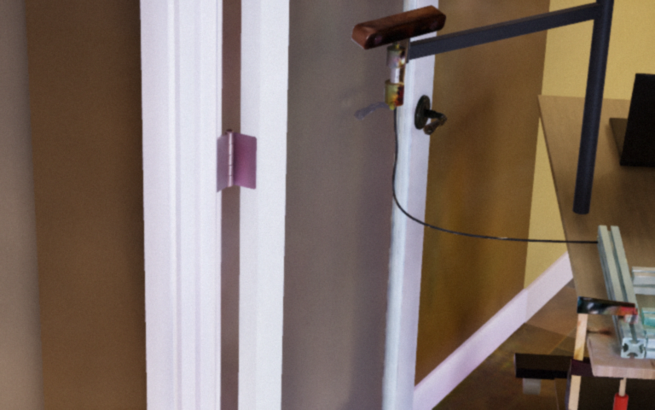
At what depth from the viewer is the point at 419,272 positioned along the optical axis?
11.180ft

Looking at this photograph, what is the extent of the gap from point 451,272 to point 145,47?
164.9 cm

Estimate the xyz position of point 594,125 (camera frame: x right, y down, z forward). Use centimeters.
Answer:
(51.2, -15.3, 318.1)

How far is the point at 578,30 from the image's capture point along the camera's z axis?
13.937 ft

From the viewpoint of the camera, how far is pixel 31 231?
273.3 centimetres

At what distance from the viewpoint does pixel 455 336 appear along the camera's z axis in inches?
158.93

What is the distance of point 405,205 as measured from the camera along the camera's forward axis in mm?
3255

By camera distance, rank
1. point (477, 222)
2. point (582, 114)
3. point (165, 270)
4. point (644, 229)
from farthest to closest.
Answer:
point (477, 222), point (582, 114), point (644, 229), point (165, 270)

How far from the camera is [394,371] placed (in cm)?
341.1

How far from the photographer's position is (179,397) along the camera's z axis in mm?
2665

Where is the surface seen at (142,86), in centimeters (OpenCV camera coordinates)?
(-27.3, -17.5, 244.6)

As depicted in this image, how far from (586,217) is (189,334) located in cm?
97.3

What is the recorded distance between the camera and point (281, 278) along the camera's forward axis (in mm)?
2753

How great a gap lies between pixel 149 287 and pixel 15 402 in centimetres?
47.8

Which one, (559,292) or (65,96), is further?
(559,292)

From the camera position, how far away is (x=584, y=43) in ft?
14.140

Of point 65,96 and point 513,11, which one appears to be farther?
point 513,11

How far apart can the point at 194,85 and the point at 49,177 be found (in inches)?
13.32

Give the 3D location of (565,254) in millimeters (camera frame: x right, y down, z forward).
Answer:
(658, 138, 4566)

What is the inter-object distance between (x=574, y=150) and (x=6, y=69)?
54.65 inches

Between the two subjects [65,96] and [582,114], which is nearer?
[65,96]

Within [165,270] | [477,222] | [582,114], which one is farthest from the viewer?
[477,222]

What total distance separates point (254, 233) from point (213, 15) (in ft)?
1.254
